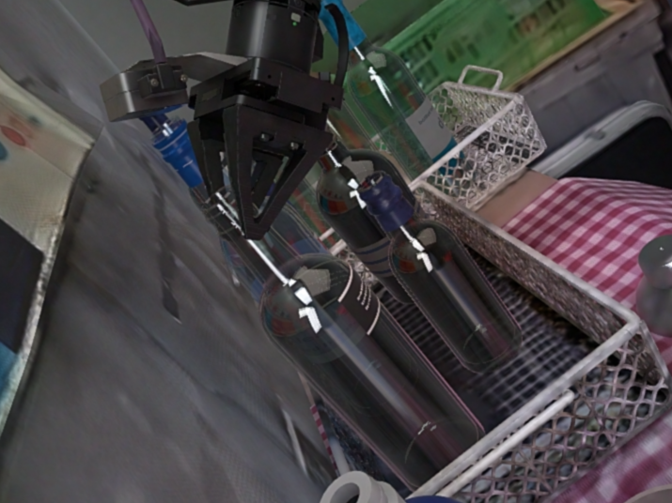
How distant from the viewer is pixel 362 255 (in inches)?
28.67

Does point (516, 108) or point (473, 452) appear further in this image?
point (516, 108)

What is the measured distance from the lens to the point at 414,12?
1508mm

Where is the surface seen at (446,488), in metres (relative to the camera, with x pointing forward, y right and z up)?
(0.414, 0.065, -0.140)

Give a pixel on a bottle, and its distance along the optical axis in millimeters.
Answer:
(320, 314), 448 millimeters

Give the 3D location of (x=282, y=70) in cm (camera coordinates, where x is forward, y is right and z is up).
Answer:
(41.2, -3.1, 10.6)

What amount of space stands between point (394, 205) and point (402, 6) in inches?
42.91

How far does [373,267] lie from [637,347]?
1.019ft

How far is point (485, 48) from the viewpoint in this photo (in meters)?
1.135

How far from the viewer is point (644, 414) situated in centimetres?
48.1

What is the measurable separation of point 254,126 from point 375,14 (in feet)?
3.907

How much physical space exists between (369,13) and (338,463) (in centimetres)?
120.9

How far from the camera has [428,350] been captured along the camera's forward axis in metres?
0.684

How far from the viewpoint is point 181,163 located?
0.543 m

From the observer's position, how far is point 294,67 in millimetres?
443

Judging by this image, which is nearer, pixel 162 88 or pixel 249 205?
pixel 162 88

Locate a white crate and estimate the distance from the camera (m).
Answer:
(499, 93), 0.853 m

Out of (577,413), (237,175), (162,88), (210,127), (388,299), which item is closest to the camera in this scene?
(162,88)

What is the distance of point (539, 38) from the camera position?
3.710 ft
